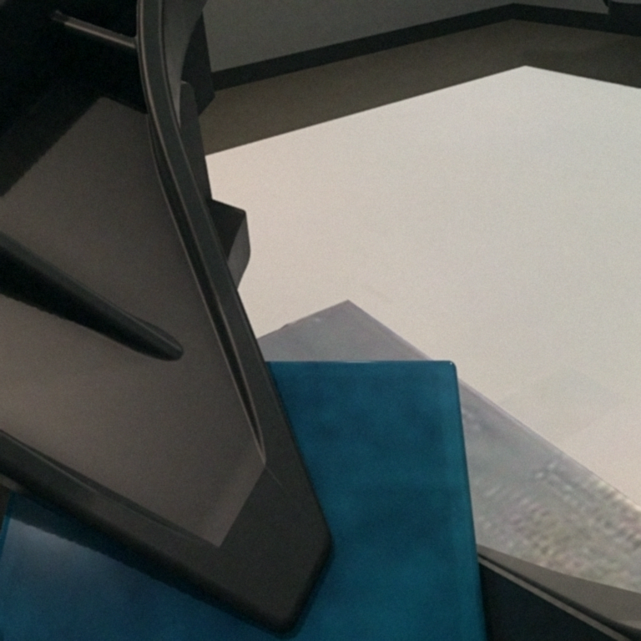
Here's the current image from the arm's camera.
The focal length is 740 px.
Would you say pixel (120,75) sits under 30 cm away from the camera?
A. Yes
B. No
A.
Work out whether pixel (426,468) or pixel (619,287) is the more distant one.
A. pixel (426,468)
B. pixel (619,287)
B.
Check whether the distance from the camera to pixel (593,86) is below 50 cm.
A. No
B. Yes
A.
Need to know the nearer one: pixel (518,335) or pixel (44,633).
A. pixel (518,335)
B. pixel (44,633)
B.
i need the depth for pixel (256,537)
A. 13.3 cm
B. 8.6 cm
B.
